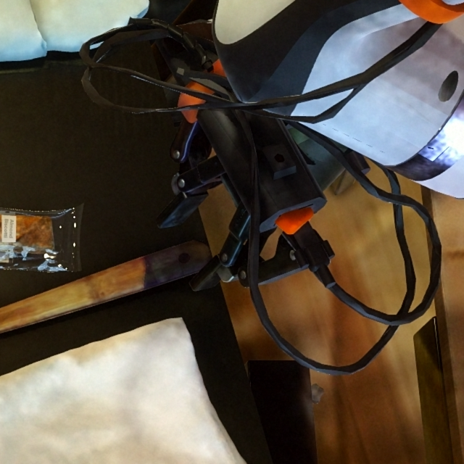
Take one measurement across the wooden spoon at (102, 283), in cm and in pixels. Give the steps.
Physical span ≈ 2.2 cm
Endpoints: (98, 271), (108, 301)
Apparent span = √((108 - 98)² + (301 - 271)²) = 32 px
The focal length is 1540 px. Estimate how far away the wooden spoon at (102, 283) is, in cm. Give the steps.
Depth = focal length · physical span / apparent span = 1540 · 2.2 / 32 = 105.9 cm
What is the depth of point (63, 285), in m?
1.062
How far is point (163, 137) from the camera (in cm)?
113.0
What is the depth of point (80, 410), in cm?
102.8
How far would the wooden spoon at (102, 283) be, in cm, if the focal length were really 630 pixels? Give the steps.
Depth = focal length · physical span / apparent span = 630 · 2.2 / 32 = 43.3 cm
